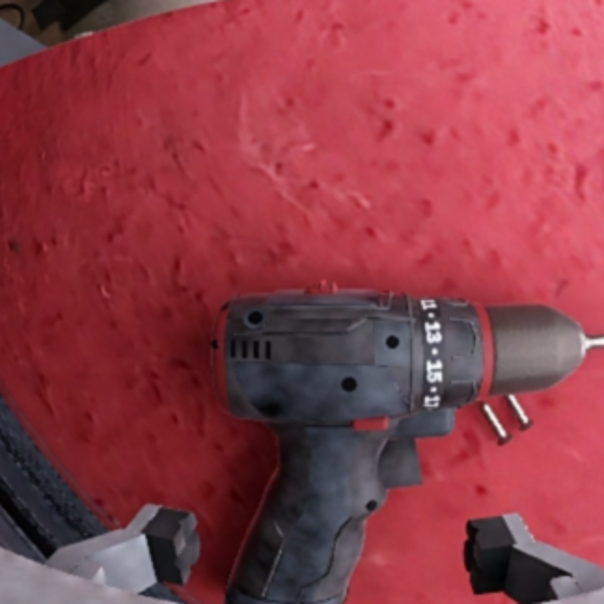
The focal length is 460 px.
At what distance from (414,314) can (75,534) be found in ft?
0.756

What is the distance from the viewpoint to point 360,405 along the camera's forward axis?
150 mm

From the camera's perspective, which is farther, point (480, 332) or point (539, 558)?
point (480, 332)

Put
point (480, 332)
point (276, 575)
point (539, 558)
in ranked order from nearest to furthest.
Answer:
point (539, 558), point (480, 332), point (276, 575)

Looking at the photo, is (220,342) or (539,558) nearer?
(539,558)

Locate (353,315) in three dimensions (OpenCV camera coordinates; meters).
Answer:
(0.017, 0.005, 0.151)

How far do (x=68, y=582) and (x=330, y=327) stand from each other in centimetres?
10.7

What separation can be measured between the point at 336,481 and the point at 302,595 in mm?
59

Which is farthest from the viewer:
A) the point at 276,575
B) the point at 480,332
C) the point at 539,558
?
the point at 276,575

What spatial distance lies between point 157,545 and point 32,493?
0.173 m

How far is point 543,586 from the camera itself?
8.9 cm

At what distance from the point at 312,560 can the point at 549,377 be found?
116 mm

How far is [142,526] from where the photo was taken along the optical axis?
0.374 feet

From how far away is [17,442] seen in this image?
23.2cm

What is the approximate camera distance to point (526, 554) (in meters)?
0.094

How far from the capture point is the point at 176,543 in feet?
0.366

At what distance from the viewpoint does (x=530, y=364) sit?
0.488ft

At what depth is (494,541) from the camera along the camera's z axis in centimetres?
10.2

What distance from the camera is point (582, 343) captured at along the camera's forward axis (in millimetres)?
153

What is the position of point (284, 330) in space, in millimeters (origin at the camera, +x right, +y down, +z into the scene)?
(-6, 9, 151)

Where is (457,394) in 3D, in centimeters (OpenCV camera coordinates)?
(5.3, 3.4, 15.3)
